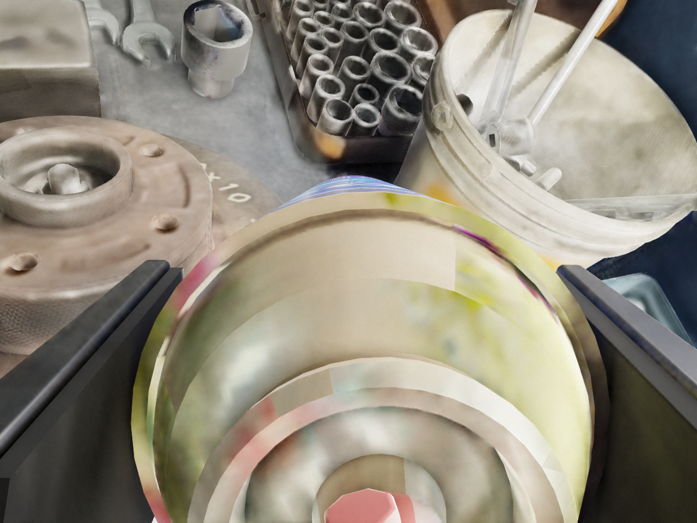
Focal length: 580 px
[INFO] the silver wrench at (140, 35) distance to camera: 49.1 cm
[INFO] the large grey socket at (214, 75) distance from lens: 46.1 cm
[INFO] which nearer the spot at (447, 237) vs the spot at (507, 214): The spot at (447, 237)
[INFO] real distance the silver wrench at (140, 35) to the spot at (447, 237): 50.6 cm
